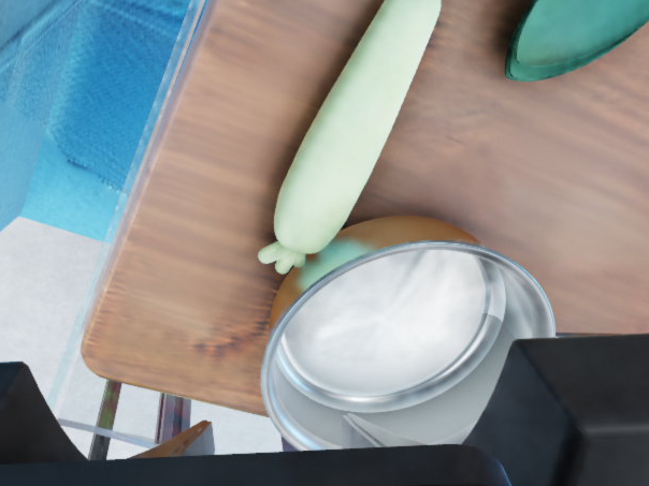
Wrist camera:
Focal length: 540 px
1. What's the depth to pixel (287, 148)?
~16.8 centimeters.
2. Camera-to-pixel (250, 102) range?
~15.8 centimeters.
3. Give the depth of pixel (554, 234) relative to the camera.
~20.5 centimeters.
4. From the camera, how far is pixel (200, 258)?
~18.3 centimeters.
5. Not the pixel distance, the real one: how far is pixel (554, 234) from pixel (287, 148)?
~10.5 centimeters.
6. How far away does pixel (294, 401) sit from the point where this was shot?
~20.5 centimeters.
